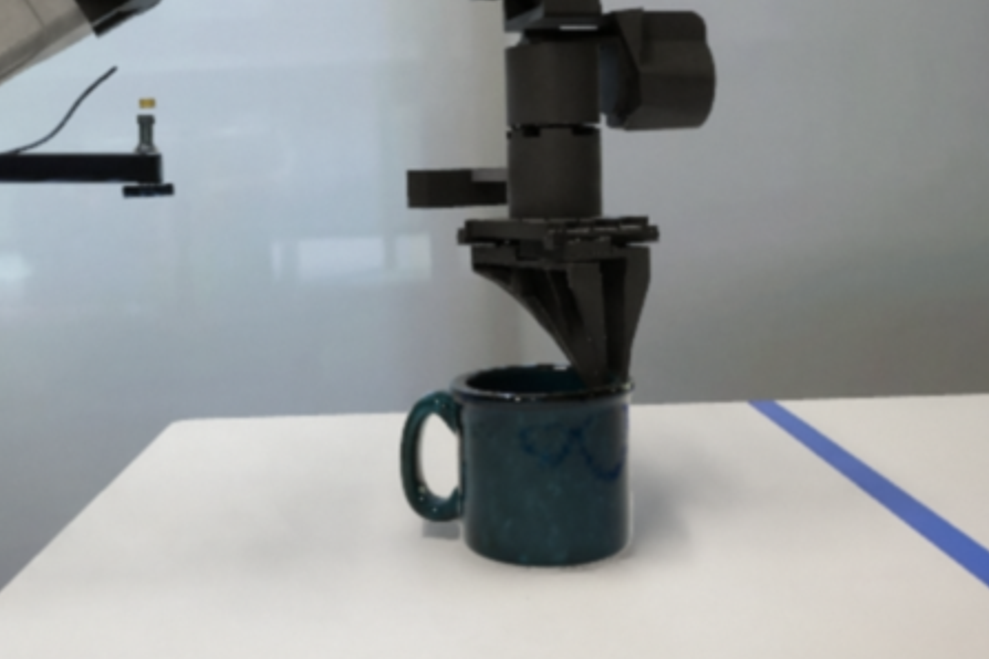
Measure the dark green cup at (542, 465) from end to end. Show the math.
Real size ~ 13.1 cm
Endpoints: (400, 464), (630, 467)
Size in the image = sqrt((630 - 400)**2 + (467 - 464)**2) = 230 px
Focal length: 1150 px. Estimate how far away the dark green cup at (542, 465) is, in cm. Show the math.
Depth = focal length * real size / size in the image = 1150 * 13.1 / 230 = 65.5 cm
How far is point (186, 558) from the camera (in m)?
0.646
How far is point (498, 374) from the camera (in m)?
0.682
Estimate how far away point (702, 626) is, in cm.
52.5
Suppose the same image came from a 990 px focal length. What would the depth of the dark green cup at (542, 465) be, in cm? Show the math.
Depth = focal length * real size / size in the image = 990 * 13.1 / 230 = 56.4 cm
